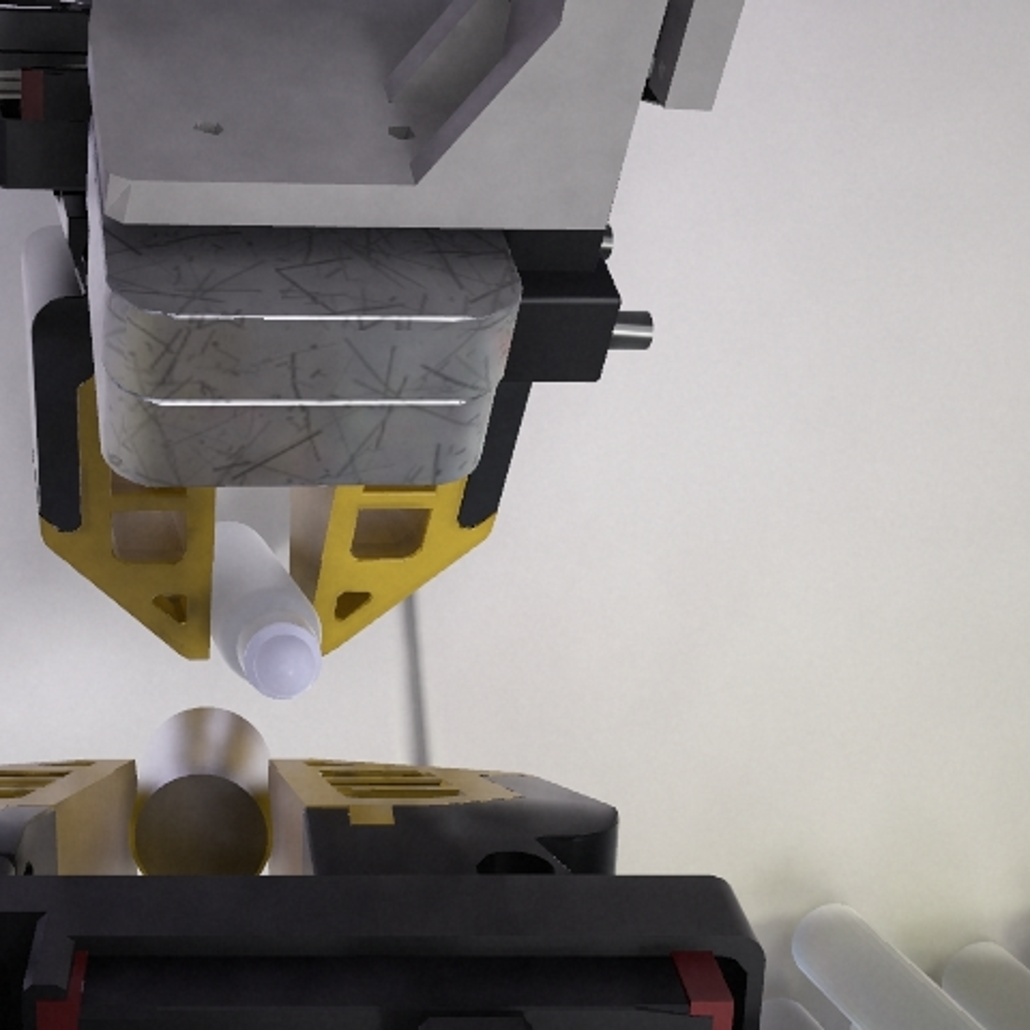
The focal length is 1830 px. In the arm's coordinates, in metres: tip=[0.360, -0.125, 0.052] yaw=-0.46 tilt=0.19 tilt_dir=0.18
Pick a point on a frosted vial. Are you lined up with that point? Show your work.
Frosted vial: pixel (256, 569)
Going straight down, the gripper lands at: (124, 591)
Gap right in the image ≈ 0.017 m
Gap up in the image ≈ 0.012 m
Image right, in the arm's axes = (cos(yaw), sin(yaw)) = (cos(-0.46), sin(-0.46)) = (0.896, -0.444)
Image up, in the arm's axes = (-sin(yaw), cos(yaw)) = (0.444, 0.896)
Move = gap right × image right + gap up × image up = 0.017 × (0.896, -0.444) + 0.012 × (0.444, 0.896) = (0.021, 0.003) m
New position = tip + move = (0.360, -0.125) + (0.021, 0.003) = (0.381, -0.122) m
Distance to move = √(0.021² + 0.003²) = 0.021 m
Lined up (within 0.02 m)? 0.021 ≥ 0.02, so no
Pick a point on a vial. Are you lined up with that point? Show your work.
Vial: pixel (852, 981)
Going straight down, the gripper lands at: (124, 591)
Gap right in the image ≈ 0.129 m
Gap up in the image ≈ -0.071 m
Image right, in the arm's axes = (cos(yaw), sin(yaw)) = (cos(-0.46), sin(-0.46)) = (0.896, -0.444)
Image up, in the arm's axes = (-sin(yaw), cos(yaw)) = (0.444, 0.896)
Move = gap right × image right + gap up × image up = 0.129 × (0.896, -0.444) + (-0.071) × (0.444, 0.896) = (0.084, -0.121) m
New position = tip + move = (0.360, -0.125) + (0.084, -0.121) = (0.444, -0.246) m
Distance to move = √(0.084² + (-0.121)²) = 0.147 m
Lined up (within 0.02 m)? 0.147 ≥ 0.02, so no
